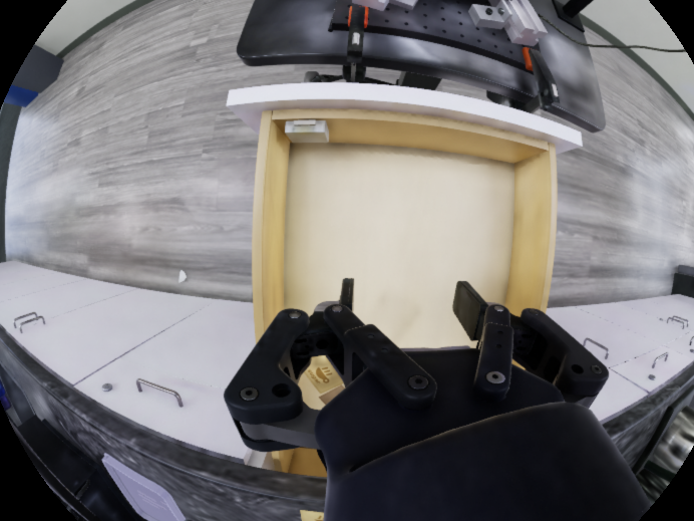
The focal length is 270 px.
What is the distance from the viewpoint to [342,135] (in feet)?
0.925

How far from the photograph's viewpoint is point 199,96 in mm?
974

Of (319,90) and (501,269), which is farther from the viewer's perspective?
(501,269)

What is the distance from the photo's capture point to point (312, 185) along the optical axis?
321mm

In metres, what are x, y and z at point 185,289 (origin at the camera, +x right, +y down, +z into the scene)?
(-0.768, 0.140, 1.097)

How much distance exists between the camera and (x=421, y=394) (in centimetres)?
6.5

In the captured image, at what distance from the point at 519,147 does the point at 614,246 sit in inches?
61.60

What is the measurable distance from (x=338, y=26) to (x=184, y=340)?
29.24 inches

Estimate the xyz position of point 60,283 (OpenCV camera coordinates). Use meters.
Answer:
(-1.522, 0.133, 0.819)

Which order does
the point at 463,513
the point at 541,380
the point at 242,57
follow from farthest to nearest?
the point at 242,57 > the point at 541,380 > the point at 463,513

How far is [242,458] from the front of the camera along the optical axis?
0.268 metres

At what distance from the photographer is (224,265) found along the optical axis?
107.4 centimetres

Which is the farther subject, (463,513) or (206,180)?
(206,180)

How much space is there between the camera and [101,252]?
109.5 centimetres

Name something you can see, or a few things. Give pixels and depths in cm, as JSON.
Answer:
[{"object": "base cabinet door", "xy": [105, 329], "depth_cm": 53.7}]

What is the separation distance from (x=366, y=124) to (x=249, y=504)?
465 millimetres

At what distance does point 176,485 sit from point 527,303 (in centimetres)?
53.7

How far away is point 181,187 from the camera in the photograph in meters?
1.034
